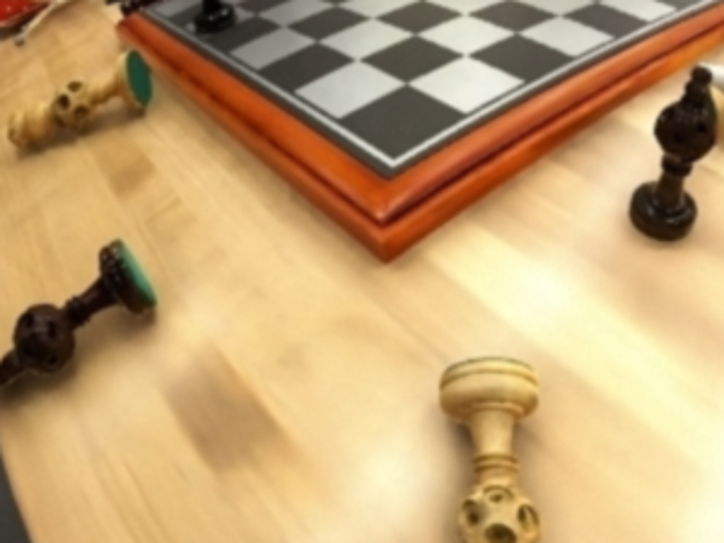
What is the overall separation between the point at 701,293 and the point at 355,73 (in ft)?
0.620

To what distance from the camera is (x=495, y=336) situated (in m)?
0.176

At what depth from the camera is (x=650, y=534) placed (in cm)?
12.4

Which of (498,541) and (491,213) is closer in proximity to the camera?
(498,541)

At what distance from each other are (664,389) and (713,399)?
0.055ft

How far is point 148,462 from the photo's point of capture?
0.168 meters

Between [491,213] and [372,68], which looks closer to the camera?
[491,213]

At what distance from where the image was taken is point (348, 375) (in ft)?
0.579

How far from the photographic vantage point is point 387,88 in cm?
25.1

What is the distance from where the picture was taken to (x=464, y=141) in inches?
8.52

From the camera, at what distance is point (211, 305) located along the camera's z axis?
0.207m

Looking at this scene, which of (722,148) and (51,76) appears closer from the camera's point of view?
(722,148)

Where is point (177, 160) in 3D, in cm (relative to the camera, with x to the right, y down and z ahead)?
(-9.8, -5.7, 27.7)

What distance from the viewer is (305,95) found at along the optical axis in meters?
0.258

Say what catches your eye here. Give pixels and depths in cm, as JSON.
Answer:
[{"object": "chess board", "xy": [372, 85], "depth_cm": 25.4}]

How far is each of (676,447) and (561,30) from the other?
0.769ft

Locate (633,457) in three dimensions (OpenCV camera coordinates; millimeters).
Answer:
(77, 54, 140)

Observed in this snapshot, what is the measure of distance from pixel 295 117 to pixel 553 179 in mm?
118
